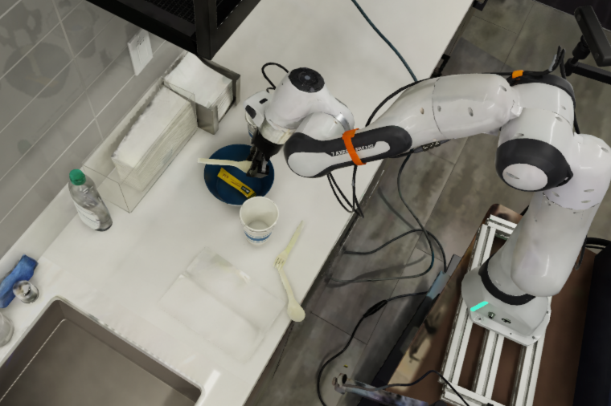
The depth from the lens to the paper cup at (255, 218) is 1.44 m.
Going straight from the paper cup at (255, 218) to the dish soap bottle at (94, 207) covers 0.38 m.
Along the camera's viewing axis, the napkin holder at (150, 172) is 1.46 m out.
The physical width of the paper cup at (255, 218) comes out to 0.09 m.
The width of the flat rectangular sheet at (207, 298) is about 0.24 m.
